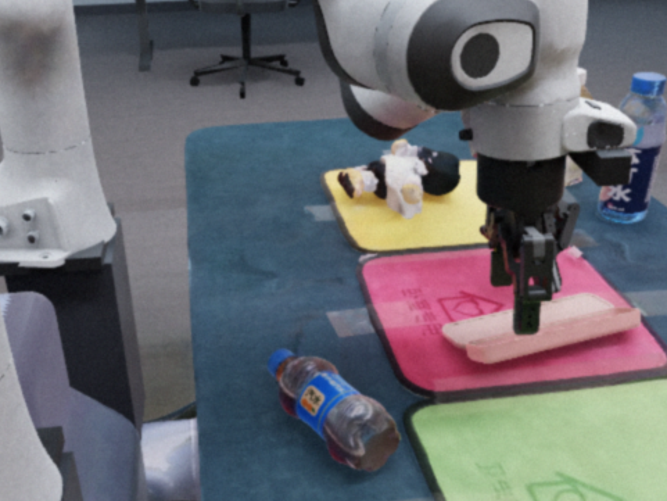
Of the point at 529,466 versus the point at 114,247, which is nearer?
the point at 529,466

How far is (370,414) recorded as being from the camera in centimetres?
68.0

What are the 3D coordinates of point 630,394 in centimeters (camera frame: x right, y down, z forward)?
(29.3, 14.3, 79.3)

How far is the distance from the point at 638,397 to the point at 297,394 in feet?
1.115

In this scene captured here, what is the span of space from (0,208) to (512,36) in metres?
0.696

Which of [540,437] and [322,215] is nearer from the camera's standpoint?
[540,437]

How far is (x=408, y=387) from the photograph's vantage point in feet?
2.616

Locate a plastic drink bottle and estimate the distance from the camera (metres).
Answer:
[345, 423], 0.675 metres

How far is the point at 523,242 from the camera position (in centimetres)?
65.9

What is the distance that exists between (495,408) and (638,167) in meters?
0.484

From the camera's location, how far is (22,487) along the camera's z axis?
1.977 feet

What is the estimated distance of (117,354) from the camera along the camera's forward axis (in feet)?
3.610

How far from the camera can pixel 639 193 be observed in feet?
3.634

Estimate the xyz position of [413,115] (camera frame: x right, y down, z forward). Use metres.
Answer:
(0.089, -0.150, 0.883)

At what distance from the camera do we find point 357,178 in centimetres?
115.0

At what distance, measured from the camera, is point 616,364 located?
83.4cm

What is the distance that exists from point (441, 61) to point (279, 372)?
13.71 inches

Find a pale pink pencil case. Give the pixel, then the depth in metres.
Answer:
(565, 315), 0.892 metres

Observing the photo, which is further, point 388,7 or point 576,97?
point 576,97
